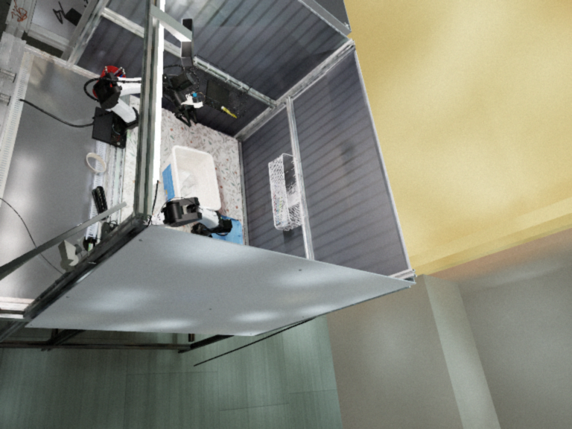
nearer of the white mesh basket at (278, 187) and the black stapler at (103, 207): the black stapler
distance camera to the spot at pixel (132, 176): 1.95 metres
the spot at pixel (200, 132) depth from viewpoint: 2.39 metres
the spot at pixel (111, 121) depth estimate: 1.98 metres
sensor-to-spot at pixel (109, 18) distance: 1.76 metres
Euclidean distance the black stapler at (103, 207) to the white mesh basket at (278, 187): 0.81 metres
spatial distance the spot at pixel (111, 121) to the spot at pixel (290, 212): 0.99 metres
depth reading for the spot at pixel (287, 3): 1.80 metres
